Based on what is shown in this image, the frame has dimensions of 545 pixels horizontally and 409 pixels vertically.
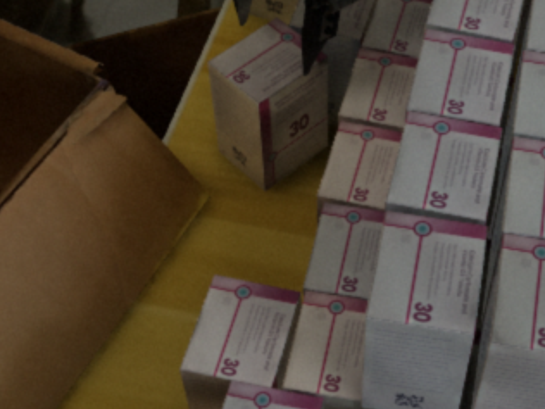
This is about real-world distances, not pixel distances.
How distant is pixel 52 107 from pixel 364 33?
24.1cm

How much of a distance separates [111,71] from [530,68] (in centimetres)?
81.5

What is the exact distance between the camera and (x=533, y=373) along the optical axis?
494 mm

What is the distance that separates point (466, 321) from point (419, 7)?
317mm

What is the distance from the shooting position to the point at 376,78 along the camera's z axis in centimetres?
70.4

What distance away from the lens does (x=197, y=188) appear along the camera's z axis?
2.495ft

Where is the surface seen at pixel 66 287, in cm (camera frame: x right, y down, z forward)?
(-12.5, 5.1, 69.2)

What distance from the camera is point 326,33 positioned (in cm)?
65.9

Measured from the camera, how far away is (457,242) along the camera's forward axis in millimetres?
513

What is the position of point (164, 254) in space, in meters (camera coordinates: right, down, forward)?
(-0.070, 0.033, 0.737)

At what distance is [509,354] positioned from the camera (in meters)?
0.48

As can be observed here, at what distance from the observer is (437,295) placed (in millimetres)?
496

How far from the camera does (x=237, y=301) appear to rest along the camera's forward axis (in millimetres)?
609
